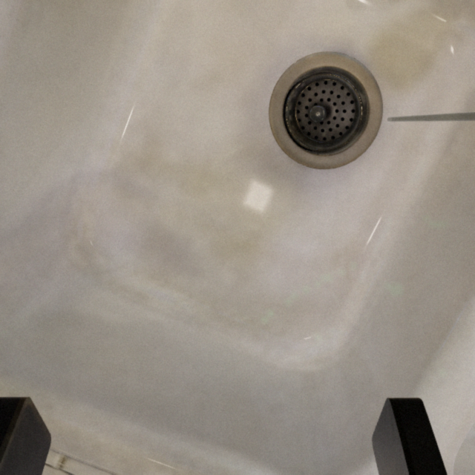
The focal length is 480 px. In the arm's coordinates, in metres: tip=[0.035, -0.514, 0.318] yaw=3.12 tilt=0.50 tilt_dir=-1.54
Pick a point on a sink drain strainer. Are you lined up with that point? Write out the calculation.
Sink drain strainer: at (323, 112)
Where the gripper would land: (240, 188)
Gap right in the picture ≈ 0.087 m
Gap up in the picture ≈ 0.079 m
Picture right, in the arm's axes = (cos(yaw), sin(yaw)) = (cos(3.12), sin(3.12)) = (-1.000, 0.022)
Picture up, in the arm's axes = (-sin(yaw), cos(yaw)) = (-0.022, -1.000)
Move = gap right · picture right + gap up · picture up = 0.087 · (-1.000, 0.022) + 0.079 · (-0.022, -1.000) = (-0.089, -0.077) m
New position = tip + move = (0.035, -0.514) + (-0.089, -0.077) = (-0.054, -0.591) m
Length of the move = √((-0.089)² + (-0.077)²) = 0.118 m
Lined up (within 0.02 m)? 0.118 ≥ 0.02, so no
